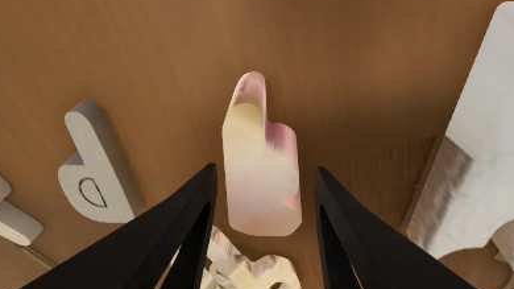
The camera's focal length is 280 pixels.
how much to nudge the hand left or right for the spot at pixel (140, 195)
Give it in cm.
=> 6.3 cm left
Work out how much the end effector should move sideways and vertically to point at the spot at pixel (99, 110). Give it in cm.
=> 6.8 cm left, 2.6 cm up
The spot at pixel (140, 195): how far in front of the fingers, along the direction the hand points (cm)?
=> ~0.9 cm
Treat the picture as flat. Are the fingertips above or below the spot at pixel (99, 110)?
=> below
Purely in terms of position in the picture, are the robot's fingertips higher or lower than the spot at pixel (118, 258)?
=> higher
